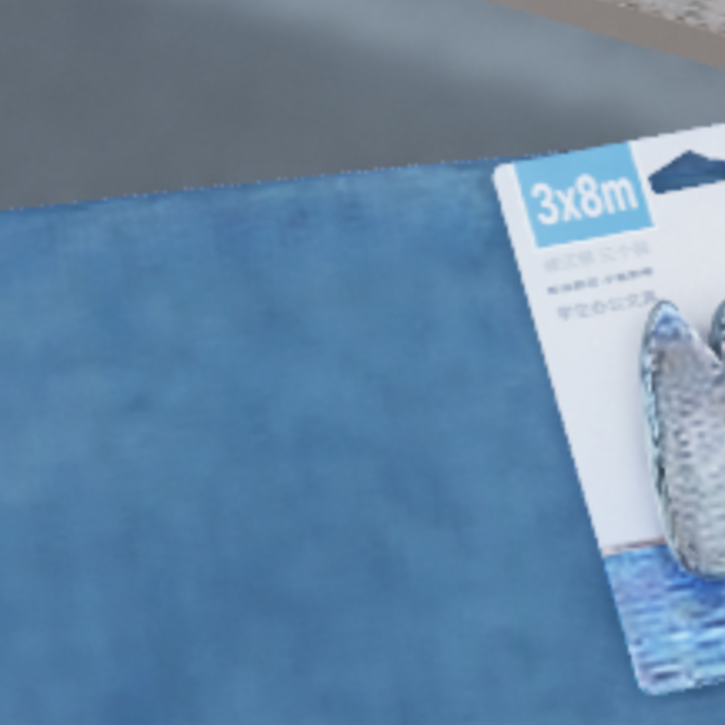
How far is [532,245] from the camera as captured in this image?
96.9 cm

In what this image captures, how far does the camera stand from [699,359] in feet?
3.087

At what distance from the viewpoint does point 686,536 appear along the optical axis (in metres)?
0.925

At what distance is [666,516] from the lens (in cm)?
93.2

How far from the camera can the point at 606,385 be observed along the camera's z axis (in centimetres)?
95.6
